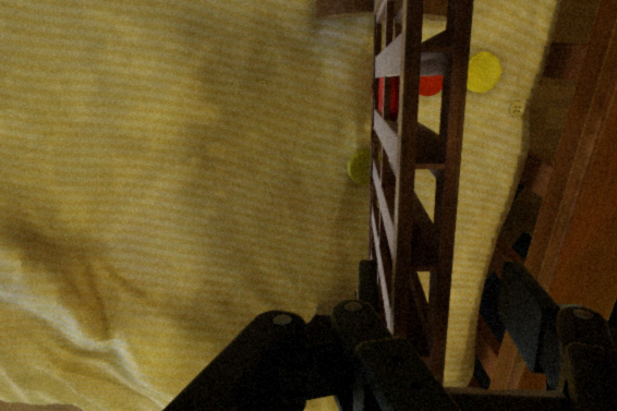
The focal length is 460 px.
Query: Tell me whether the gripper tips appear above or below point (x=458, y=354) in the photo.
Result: Above
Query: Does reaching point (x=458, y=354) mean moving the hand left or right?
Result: Right
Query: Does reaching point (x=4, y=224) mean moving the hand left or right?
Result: Left
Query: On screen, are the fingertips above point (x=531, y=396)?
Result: Yes
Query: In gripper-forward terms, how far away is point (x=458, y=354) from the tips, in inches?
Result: 10.7 inches
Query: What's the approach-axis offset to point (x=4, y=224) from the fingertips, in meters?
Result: 0.185 meters
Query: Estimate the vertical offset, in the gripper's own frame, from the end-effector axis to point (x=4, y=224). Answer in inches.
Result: Down 1.6 inches
